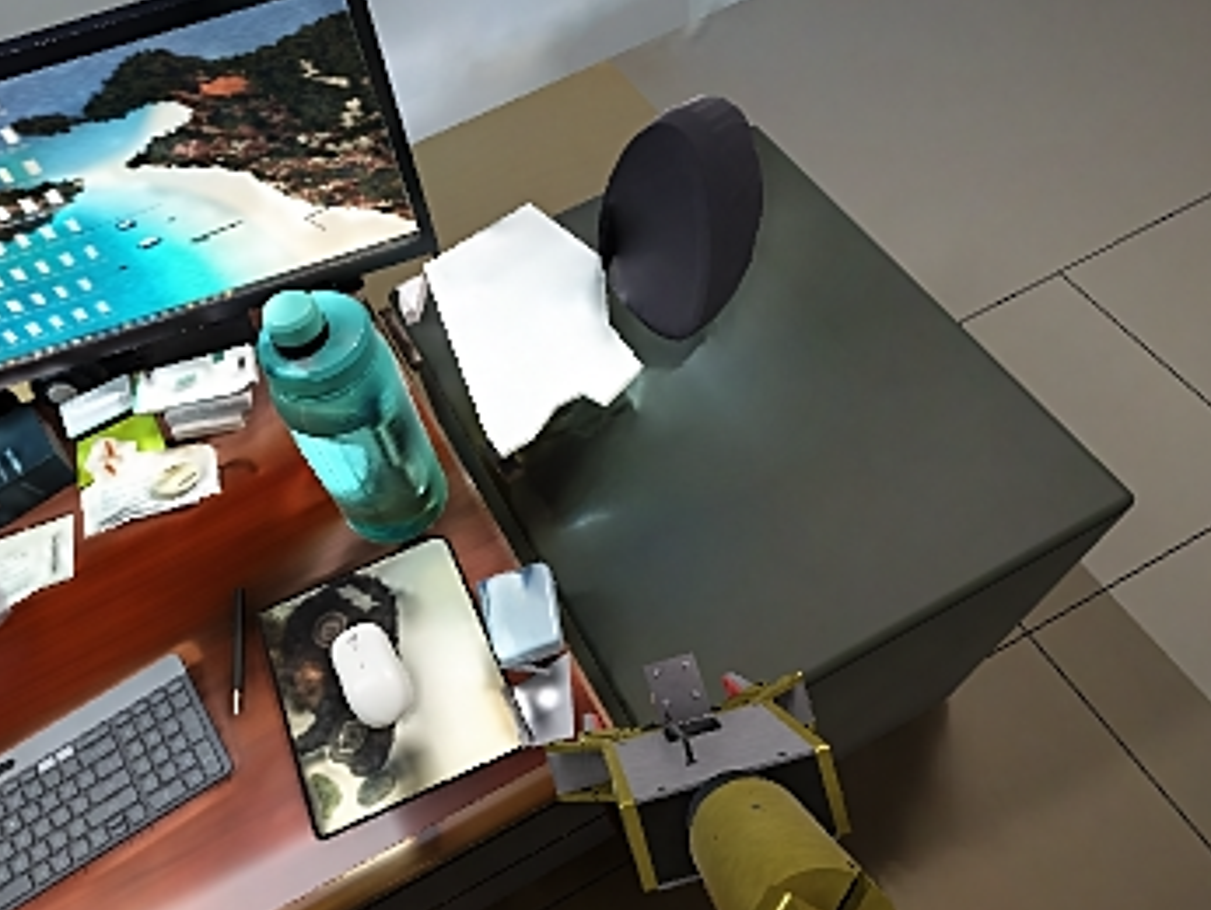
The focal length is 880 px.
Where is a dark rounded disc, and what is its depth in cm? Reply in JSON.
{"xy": [649, 243], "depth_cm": 101.6}
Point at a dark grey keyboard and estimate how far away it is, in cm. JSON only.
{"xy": [82, 799], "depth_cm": 79.9}
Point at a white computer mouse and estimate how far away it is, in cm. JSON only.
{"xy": [376, 705], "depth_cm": 79.4}
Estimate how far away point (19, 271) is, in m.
0.858
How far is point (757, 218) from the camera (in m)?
1.102
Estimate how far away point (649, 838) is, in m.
0.367
